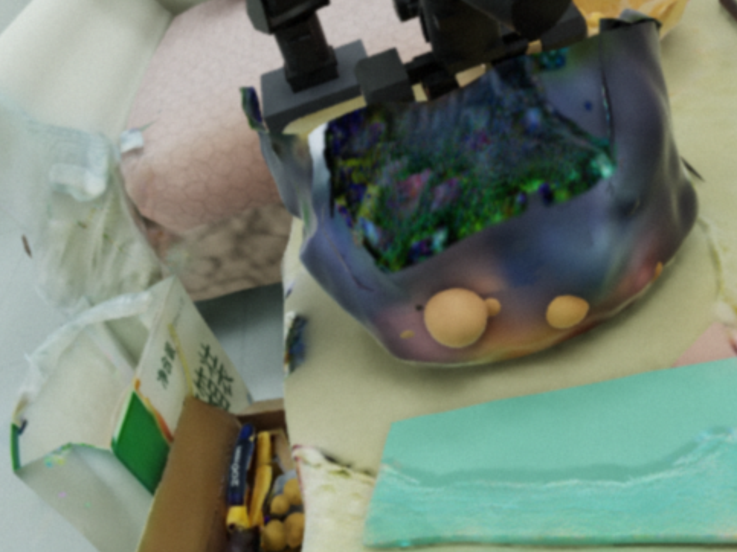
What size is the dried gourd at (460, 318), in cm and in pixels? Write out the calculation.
Real size ≈ 3.6 cm
Edge pixels: (425, 307), (485, 327)
Apparent size = sqrt((485 - 425)^2 + (327 - 307)^2) = 63 px
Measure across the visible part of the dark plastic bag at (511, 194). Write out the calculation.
Real size ≈ 23.0 cm
Edge pixels: (302, 237), (681, 161)
Apparent size = sqrt((681 - 302)^2 + (237 - 161)^2) = 387 px
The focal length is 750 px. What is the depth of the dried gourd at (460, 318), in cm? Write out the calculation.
Distance = focal length * real size / apparent size = 750 * 3.6 / 63 = 42.9 cm
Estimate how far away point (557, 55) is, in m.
0.41
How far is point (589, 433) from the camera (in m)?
0.40
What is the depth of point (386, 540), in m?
0.39
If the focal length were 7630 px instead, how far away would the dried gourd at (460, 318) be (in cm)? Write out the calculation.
Distance = focal length * real size / apparent size = 7630 * 3.6 / 63 = 436.0 cm
